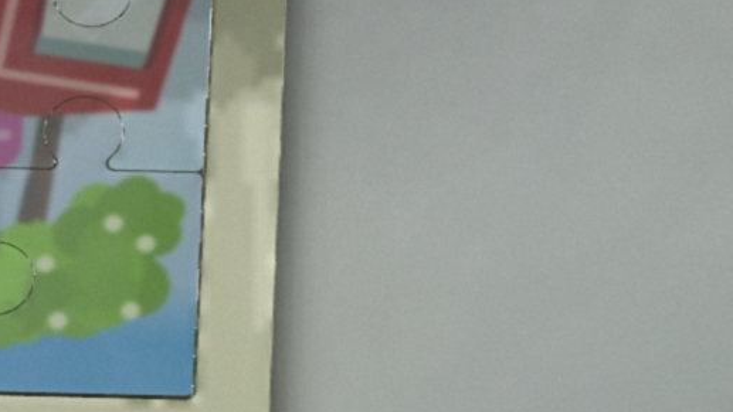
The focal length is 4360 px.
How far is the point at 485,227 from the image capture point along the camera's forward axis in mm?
535

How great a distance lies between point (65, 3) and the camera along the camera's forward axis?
0.543 m

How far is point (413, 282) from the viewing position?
53.2 centimetres

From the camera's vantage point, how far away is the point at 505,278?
0.532 metres

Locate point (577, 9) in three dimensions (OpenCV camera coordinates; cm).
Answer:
(2.7, -2.5, 54.8)

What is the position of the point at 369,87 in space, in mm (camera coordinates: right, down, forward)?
(0, -15, 544)

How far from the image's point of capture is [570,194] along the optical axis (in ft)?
1.762

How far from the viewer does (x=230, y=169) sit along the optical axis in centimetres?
53.3

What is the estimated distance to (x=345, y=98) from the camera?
21.38 inches

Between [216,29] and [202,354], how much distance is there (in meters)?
0.044

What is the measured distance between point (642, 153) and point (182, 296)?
0.061 m

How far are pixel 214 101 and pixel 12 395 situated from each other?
46 mm

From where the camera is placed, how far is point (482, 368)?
1.728 ft

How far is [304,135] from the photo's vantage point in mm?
541

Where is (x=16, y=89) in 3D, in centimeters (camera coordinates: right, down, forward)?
(-4.3, -1.4, 53.8)
